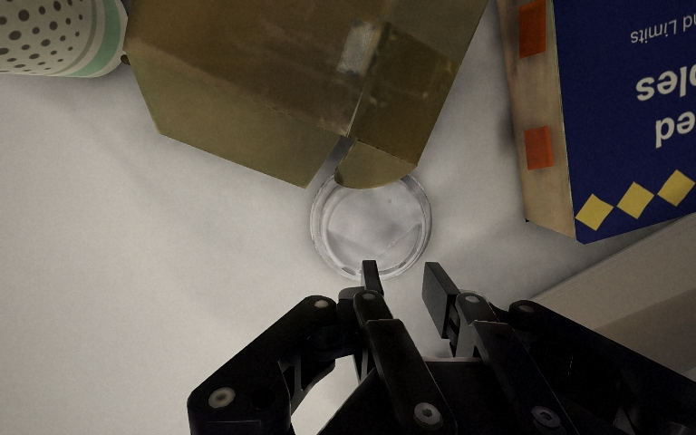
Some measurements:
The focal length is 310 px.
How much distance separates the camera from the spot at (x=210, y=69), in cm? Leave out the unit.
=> 15.1
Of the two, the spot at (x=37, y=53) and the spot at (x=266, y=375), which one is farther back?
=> spot at (x=37, y=53)
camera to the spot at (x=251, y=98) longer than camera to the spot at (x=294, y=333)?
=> yep
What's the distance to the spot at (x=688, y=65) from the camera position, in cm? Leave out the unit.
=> 17.2
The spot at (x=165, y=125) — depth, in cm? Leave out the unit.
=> 16.9
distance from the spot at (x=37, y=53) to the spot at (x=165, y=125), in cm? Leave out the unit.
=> 5.4
